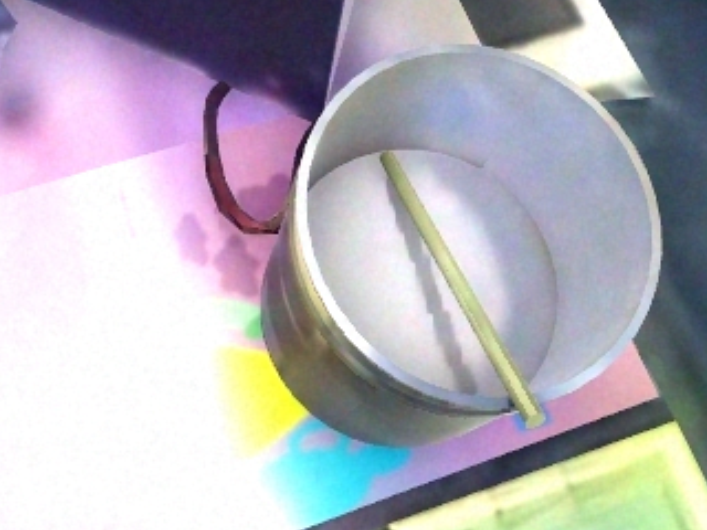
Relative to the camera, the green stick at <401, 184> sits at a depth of 0.33 metres.
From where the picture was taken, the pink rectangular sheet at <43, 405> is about 0.33 metres away.
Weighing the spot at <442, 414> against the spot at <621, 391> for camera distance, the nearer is the spot at <442, 414>.
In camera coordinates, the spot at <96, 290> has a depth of 0.35 metres.
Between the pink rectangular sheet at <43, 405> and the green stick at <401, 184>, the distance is 0.17 metres.
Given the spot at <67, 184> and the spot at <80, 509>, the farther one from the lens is the spot at <67, 184>.
